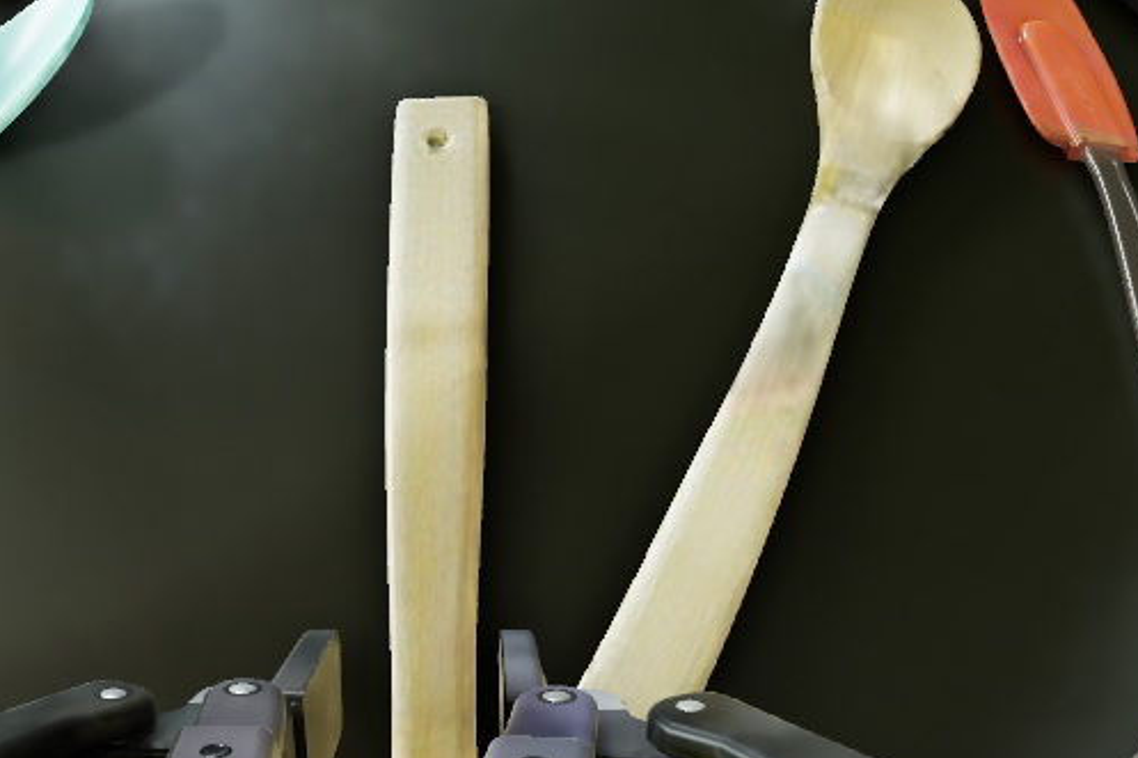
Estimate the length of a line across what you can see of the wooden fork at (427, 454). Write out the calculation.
Physical size ≈ 2.2 cm
Endpoints: (387, 454), (482, 456)
Apparent size = sqrt((482 - 387)^2 + (456 - 454)^2) = 95 px
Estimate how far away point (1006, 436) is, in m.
0.192
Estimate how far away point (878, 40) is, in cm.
22.6
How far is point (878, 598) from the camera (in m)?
0.180
